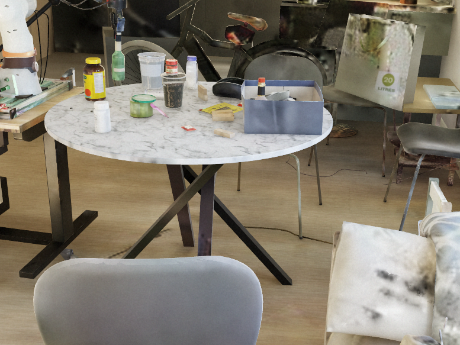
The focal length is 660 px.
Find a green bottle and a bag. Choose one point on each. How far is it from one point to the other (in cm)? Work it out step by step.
Green bottle: pixel (117, 62), depth ≈ 258.1 cm
Bag: pixel (393, 55), depth ≈ 369.2 cm
Offset in the image plane ≈ 132.5 cm
Depth offset = 369.2 - 258.1 = 111.1 cm
Distance = sqrt(offset in the image plane^2 + depth offset^2) = sqrt(132.5^2 + 111.1^2) = 172.9 cm
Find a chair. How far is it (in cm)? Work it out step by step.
Position in the image: (120, 340)
Edges: (35, 317), (261, 317)
Size in pixels = 261 - 35 = 226 px
Real size ≈ 46.3 cm
Depth = focal length * real size / size in pixels = 660 * 46.3 / 226 = 135.2 cm
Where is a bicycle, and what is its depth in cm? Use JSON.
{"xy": [239, 38], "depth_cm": 439.7}
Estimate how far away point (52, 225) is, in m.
2.768
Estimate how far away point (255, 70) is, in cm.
341.5
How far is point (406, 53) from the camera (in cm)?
364.0
